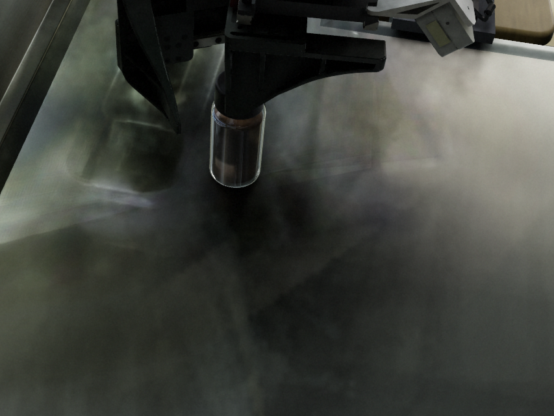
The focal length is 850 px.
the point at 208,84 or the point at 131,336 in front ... the point at 131,336
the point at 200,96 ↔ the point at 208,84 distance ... 0.017 m
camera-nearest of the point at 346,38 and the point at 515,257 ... the point at 346,38
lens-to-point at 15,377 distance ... 0.549 m
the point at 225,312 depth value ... 0.594 m
